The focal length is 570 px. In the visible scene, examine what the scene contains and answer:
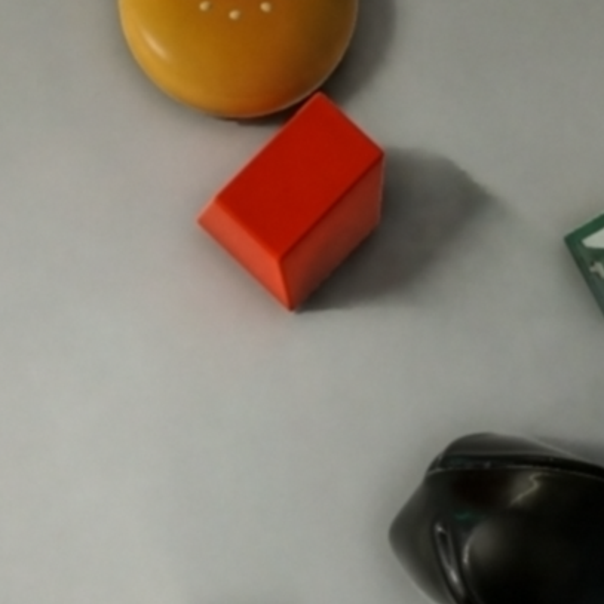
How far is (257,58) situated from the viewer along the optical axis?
17.7 cm

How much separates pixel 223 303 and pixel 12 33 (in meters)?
0.109

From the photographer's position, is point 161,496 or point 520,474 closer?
point 520,474

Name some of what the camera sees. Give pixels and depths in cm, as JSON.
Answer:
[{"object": "red block", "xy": [310, 215], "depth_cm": 15.1}]

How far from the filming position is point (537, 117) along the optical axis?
20.2cm

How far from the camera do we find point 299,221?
0.492ft

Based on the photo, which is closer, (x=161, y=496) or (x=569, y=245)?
(x=161, y=496)

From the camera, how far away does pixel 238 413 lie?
0.168 m

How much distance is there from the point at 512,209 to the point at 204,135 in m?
0.099

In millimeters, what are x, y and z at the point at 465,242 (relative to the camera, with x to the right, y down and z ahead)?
(49, -16, 190)

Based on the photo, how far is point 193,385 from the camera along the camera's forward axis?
0.169 m

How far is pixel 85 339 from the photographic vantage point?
0.168 meters

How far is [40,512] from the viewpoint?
0.505 ft

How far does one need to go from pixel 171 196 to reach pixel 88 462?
0.282 ft

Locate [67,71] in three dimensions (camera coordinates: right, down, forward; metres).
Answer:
(-0.075, -0.071, 0.187)

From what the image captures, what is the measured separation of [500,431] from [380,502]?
4.3 centimetres

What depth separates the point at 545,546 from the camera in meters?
0.116

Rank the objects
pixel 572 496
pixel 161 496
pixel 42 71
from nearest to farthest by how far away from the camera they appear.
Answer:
pixel 572 496 → pixel 161 496 → pixel 42 71
